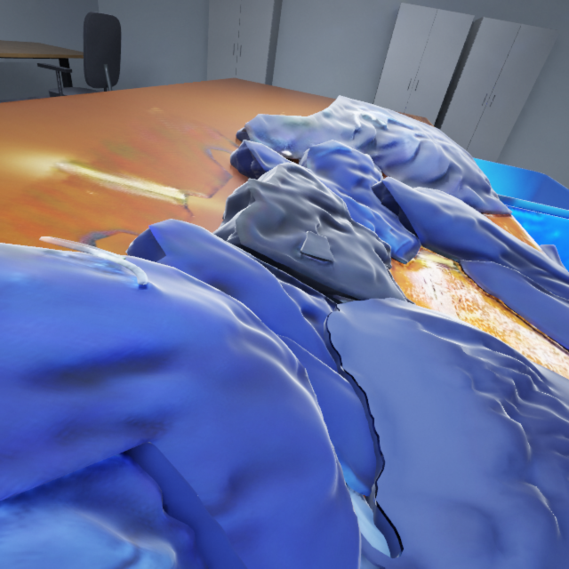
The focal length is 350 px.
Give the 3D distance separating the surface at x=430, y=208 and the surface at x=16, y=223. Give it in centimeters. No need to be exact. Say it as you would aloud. ninety-five centimetres
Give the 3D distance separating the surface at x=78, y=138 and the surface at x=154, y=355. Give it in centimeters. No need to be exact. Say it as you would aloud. one hundred twenty-seven centimetres
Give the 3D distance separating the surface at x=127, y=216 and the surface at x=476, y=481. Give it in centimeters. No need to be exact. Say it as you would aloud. eighty centimetres
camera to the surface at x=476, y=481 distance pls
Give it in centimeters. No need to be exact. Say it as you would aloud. thirty-three centimetres
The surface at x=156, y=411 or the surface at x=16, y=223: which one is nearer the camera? the surface at x=156, y=411
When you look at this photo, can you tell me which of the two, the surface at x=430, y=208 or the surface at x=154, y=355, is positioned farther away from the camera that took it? the surface at x=430, y=208
